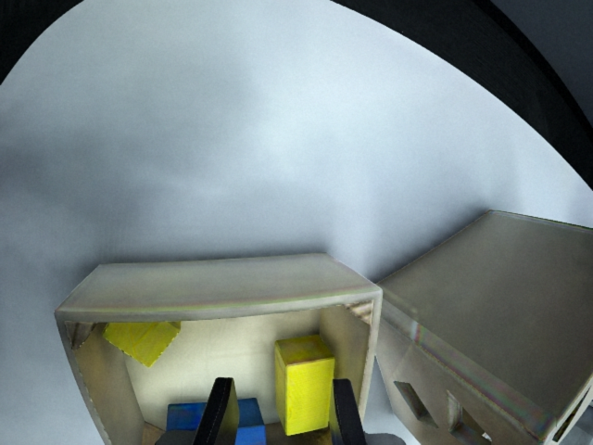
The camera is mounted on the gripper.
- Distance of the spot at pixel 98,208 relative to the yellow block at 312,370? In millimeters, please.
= 145
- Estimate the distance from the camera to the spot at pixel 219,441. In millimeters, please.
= 69
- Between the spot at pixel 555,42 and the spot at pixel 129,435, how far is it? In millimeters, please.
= 1980
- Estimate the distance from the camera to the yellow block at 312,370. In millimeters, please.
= 151
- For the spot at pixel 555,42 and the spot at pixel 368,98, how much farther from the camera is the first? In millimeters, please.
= 788
